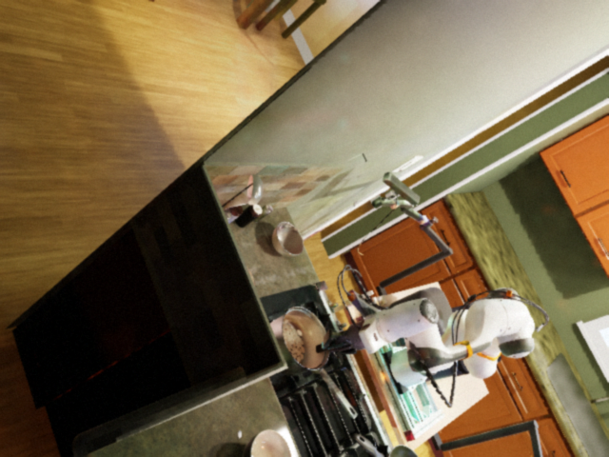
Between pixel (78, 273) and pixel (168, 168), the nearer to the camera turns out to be pixel (78, 273).
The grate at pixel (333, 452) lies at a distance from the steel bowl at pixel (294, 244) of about 0.7 meters.
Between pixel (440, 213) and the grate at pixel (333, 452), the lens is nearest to the grate at pixel (333, 452).
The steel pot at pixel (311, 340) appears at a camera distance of 1.6 meters.
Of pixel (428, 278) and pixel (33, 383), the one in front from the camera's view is pixel (33, 383).
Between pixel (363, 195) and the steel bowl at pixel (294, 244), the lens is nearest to the steel bowl at pixel (294, 244).
